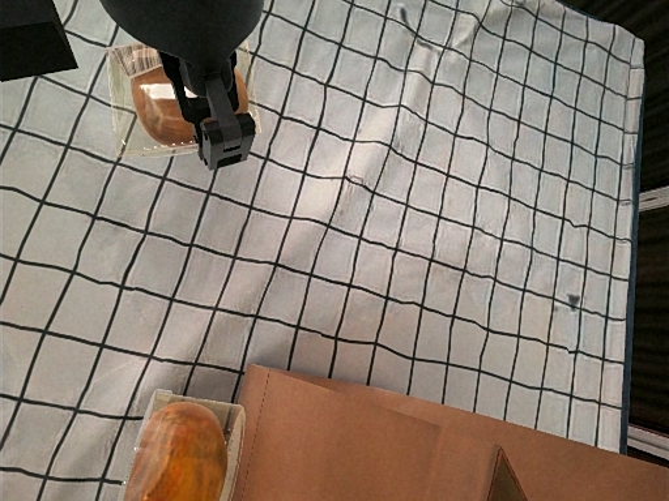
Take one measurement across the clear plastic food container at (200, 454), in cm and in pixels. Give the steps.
Physical size ≈ 5.3 cm
Opposite edges: (154, 446), (240, 461)
Apparent size = √((240 − 154)² + (461 − 446)²) = 87 px
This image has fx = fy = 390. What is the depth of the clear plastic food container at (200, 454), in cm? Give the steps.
Depth = focal length × physical size / apparent size = 390 × 5.3 / 87 = 23.8 cm
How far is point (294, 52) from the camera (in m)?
0.388
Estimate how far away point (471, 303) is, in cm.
40.4
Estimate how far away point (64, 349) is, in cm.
30.0
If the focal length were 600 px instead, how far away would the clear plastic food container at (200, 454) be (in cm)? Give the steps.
Depth = focal length × physical size / apparent size = 600 × 5.3 / 87 = 36.6 cm
